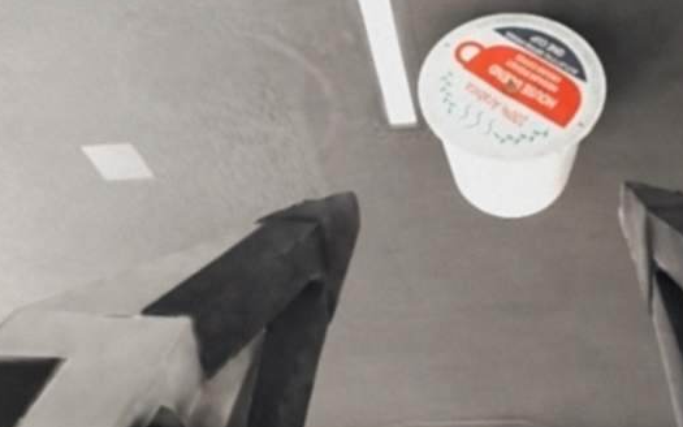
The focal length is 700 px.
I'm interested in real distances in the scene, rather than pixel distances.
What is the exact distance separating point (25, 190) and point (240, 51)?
12.4cm

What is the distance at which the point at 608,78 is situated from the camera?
0.688 feet

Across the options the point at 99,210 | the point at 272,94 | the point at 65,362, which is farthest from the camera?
the point at 99,210

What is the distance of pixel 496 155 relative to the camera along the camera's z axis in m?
0.174

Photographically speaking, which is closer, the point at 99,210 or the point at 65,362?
the point at 65,362

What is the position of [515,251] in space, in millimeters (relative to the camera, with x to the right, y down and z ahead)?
(74, 16, 295)

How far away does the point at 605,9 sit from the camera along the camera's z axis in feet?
0.619

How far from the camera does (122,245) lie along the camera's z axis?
1.061ft

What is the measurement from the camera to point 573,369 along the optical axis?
381 millimetres

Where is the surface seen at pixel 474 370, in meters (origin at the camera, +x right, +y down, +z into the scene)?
(0.075, 0.086, 0.394)

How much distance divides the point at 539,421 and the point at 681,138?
0.268 metres

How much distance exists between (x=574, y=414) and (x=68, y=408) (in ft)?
1.316

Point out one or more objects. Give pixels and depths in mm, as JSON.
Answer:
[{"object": "white coffee capsule", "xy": [527, 95], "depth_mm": 182}]

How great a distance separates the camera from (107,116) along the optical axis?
255 millimetres

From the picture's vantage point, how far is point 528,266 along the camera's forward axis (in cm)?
30.3

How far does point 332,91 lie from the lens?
231 millimetres

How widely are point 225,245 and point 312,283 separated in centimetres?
2.5
